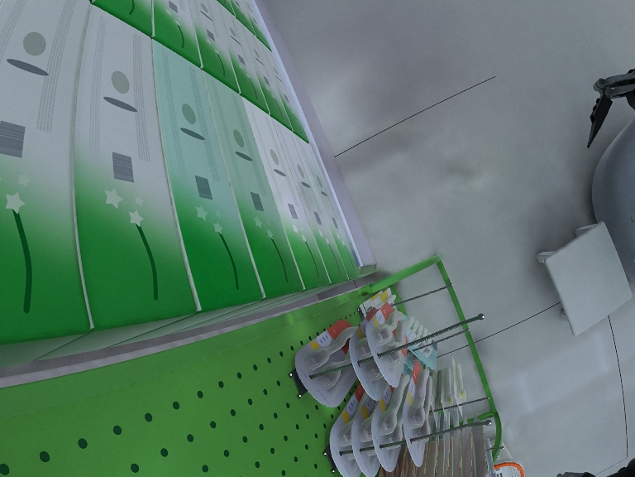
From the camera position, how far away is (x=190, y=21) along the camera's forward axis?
515 millimetres

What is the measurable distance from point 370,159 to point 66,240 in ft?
3.39

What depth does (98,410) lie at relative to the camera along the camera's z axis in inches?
5.17

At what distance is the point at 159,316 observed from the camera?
0.25 meters

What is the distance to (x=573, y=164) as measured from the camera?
2.688ft

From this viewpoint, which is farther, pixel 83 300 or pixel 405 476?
pixel 405 476

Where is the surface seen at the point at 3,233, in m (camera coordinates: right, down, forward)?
(-0.211, -0.003, 0.141)

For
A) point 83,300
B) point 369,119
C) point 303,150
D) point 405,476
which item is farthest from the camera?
point 369,119

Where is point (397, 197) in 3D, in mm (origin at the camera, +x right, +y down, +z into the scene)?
(274, -140, 1064)

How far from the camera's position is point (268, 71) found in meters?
0.86

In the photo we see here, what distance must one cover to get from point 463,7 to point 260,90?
3.178 ft

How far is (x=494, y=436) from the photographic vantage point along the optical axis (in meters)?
0.87

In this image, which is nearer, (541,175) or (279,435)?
(279,435)

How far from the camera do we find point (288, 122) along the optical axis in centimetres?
82.4

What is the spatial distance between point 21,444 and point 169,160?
1.063ft

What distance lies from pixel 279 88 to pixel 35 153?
82.5 centimetres

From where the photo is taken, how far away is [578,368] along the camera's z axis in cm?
77.1
